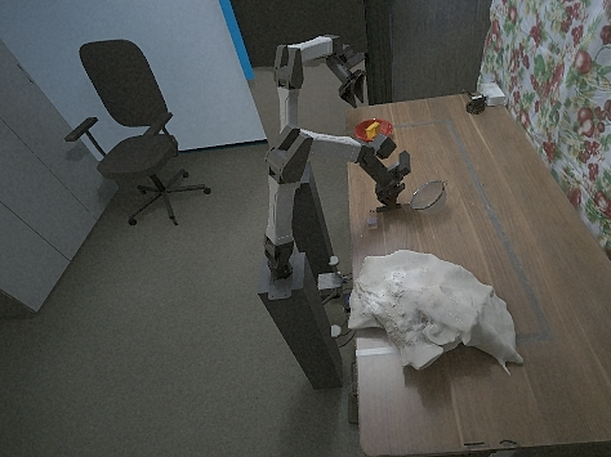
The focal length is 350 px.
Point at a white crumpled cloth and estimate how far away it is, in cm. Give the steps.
Position in the image: (436, 299)
Edges: (350, 306), (511, 315)
Size in pixels = sqrt((511 - 350)^2 + (315 - 306)^2) = 161 px
Actual size: about 41.2 cm
Distance from the camera = focal length * actual size / size in pixels = 350 * 41.2 / 161 = 89.6 cm
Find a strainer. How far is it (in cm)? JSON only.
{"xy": [422, 202], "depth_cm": 121.6}
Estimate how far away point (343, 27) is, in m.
2.433
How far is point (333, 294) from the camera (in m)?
1.592
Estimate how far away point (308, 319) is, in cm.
118.9
